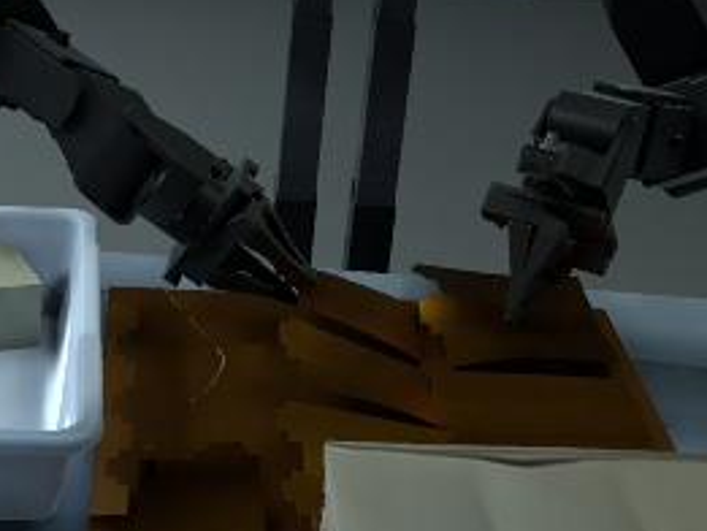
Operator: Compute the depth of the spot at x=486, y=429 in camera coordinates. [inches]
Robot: roughly 45.9 inches
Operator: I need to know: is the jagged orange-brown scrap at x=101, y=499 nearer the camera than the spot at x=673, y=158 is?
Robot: yes
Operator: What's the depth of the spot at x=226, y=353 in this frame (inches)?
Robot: roughly 48.3 inches
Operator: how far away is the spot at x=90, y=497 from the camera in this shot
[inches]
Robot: roughly 41.1 inches
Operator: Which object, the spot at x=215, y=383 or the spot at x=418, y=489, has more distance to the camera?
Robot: the spot at x=215, y=383
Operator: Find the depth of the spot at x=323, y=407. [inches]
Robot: roughly 44.4 inches
